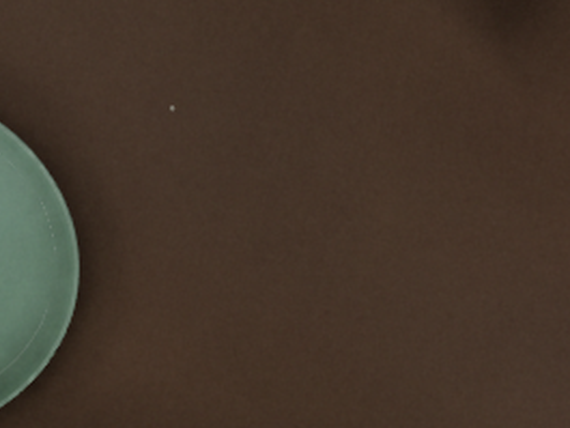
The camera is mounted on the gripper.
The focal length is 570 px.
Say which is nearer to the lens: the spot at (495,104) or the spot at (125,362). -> the spot at (125,362)
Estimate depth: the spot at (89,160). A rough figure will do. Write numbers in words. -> thirty-two centimetres
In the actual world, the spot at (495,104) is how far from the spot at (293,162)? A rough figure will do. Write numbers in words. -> sixteen centimetres
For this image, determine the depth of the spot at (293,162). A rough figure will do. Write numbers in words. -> thirty-seven centimetres
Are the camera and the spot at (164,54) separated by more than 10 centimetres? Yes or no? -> yes
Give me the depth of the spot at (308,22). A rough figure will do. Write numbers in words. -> thirty-seven centimetres
